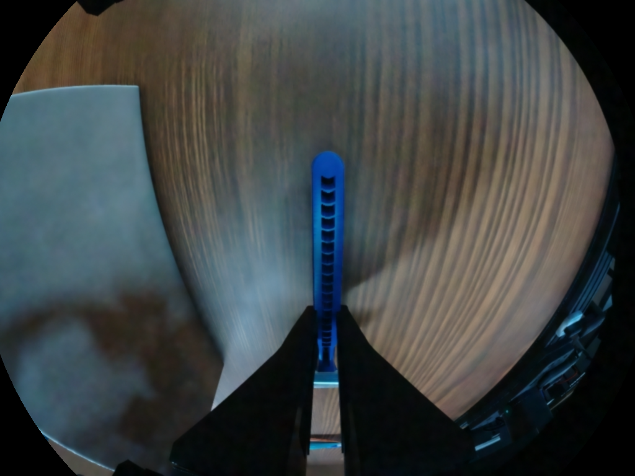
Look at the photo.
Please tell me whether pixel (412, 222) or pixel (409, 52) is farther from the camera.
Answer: pixel (412, 222)
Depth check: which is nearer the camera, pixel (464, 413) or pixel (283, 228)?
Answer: pixel (283, 228)
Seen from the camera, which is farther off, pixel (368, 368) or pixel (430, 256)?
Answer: pixel (430, 256)
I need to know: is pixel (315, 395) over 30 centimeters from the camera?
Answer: no
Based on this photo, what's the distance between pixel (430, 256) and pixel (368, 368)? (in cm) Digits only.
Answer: 7.2
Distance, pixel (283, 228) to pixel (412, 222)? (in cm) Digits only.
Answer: 5.7
